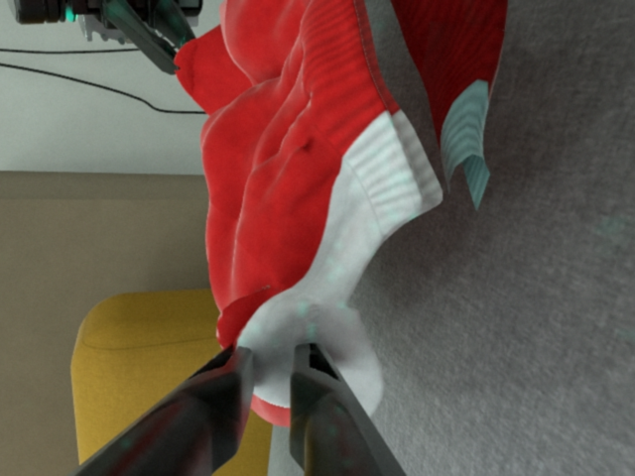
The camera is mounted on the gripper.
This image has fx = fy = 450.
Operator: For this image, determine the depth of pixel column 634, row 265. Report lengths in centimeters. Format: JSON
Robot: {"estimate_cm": 15.3}
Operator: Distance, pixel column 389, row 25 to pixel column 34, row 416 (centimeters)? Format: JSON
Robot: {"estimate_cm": 111.9}
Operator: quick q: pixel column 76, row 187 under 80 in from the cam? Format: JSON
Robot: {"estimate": true}
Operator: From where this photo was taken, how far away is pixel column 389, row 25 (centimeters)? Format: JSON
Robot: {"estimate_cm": 31.6}
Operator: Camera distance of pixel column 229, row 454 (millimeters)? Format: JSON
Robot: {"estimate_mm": 79}
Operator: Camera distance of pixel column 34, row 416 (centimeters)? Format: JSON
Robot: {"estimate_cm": 101.2}
